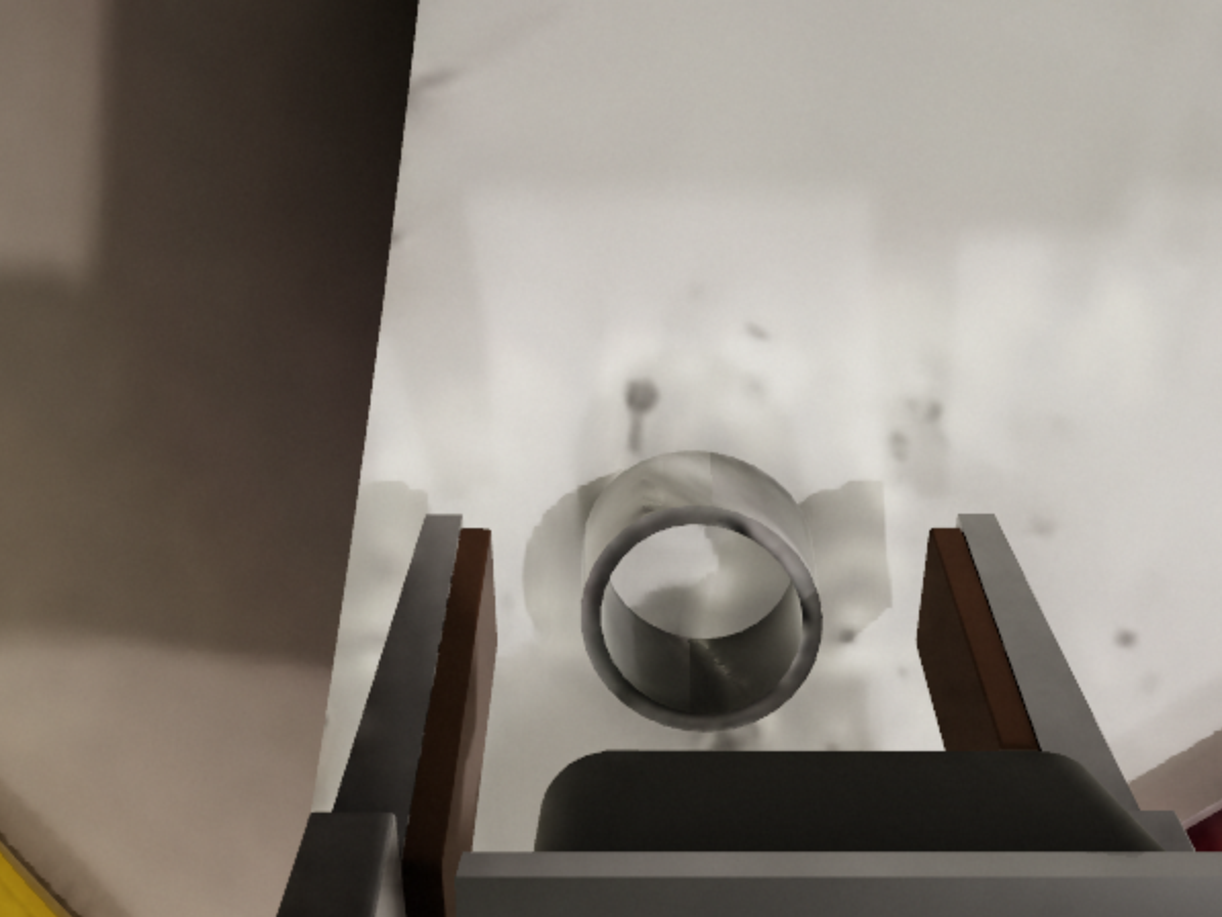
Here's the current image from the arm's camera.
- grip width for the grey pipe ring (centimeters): 2.5
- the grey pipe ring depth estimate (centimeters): 15.5
